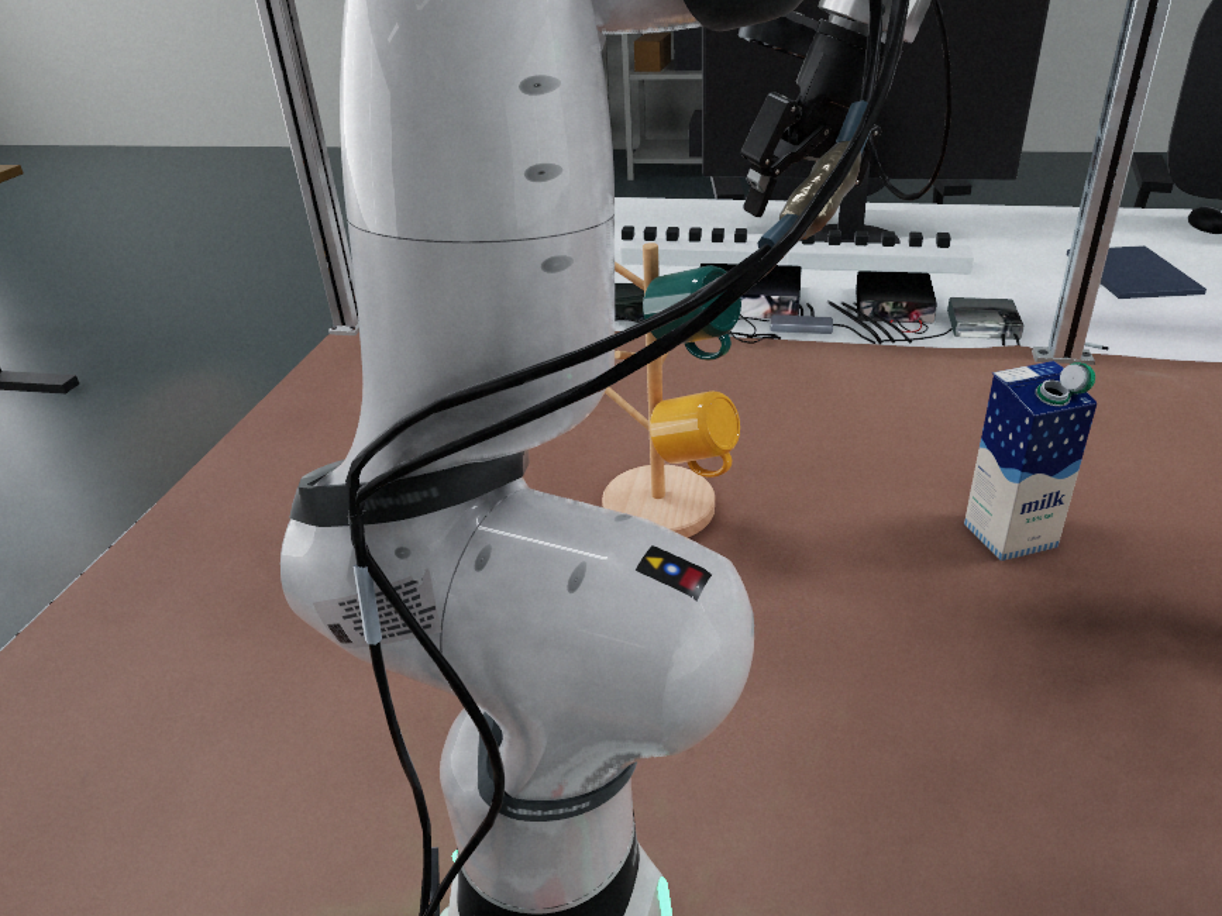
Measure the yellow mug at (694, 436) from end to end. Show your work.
Actual size ≈ 9.5 cm
Endpoints: (654, 445), (739, 428)
Size in pixels = √((739 − 654)² + (445 − 428)²) = 87 px
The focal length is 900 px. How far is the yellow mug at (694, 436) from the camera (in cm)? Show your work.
Distance = focal length × actual size / size in pixels = 900 × 9.5 / 87 = 98.3 cm
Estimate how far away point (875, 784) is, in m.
0.76
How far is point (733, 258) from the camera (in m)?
1.73
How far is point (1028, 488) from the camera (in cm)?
93.6
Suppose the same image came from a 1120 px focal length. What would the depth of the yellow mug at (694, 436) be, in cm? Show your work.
Distance = focal length × actual size / size in pixels = 1120 × 9.5 / 87 = 122.3 cm
